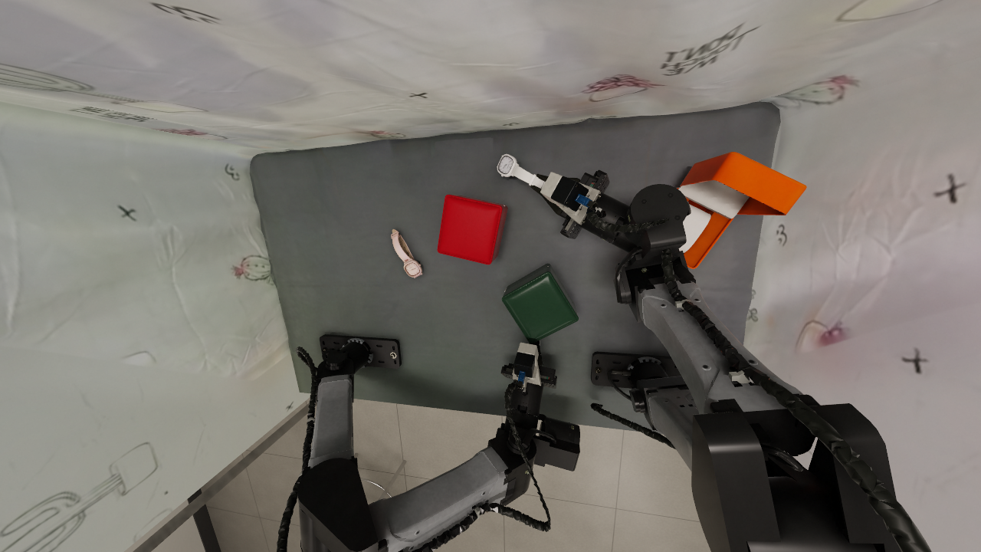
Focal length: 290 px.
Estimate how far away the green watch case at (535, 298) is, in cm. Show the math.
Physical size ≈ 11.7 cm
Edge pixels: (523, 276), (555, 332)
Size in pixels = √((555 - 523)² + (332 - 276)²) = 64 px
Distance = focal length · physical size / size in pixels = 290 · 11.7 / 64 = 53.0 cm
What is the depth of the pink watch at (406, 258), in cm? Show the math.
Physical size ≈ 10.1 cm
Edge pixels: (390, 234), (418, 275)
Size in pixels = √((418 - 390)² + (275 - 234)²) = 50 px
Distance = focal length · physical size / size in pixels = 290 · 10.1 / 50 = 58.6 cm
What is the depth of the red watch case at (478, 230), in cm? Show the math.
Physical size ≈ 11.2 cm
Edge pixels: (440, 223), (501, 235)
Size in pixels = √((501 - 440)² + (235 - 223)²) = 62 px
Distance = focal length · physical size / size in pixels = 290 · 11.2 / 62 = 52.4 cm
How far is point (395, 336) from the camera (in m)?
0.674
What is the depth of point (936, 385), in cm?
26.4
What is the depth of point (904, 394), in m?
0.287
